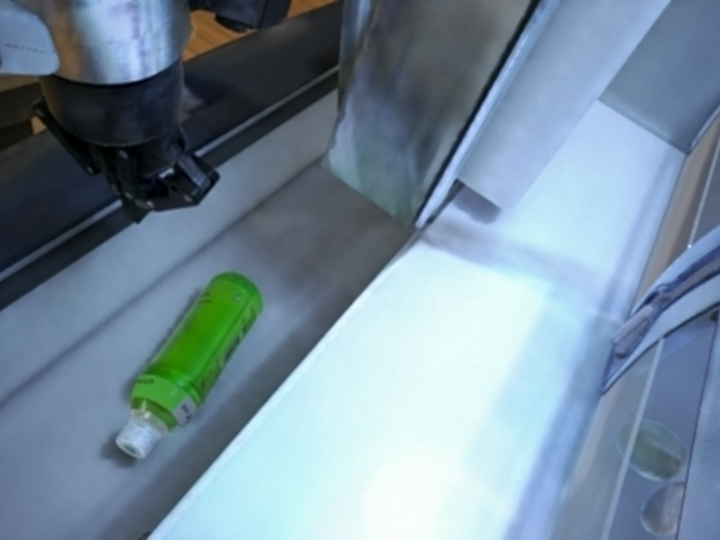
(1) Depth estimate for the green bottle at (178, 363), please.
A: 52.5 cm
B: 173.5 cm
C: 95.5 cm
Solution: A
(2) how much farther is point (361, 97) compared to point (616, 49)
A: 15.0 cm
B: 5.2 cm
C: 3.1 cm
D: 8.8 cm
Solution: D
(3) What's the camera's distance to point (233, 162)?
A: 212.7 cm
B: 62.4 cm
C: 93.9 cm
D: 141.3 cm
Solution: B
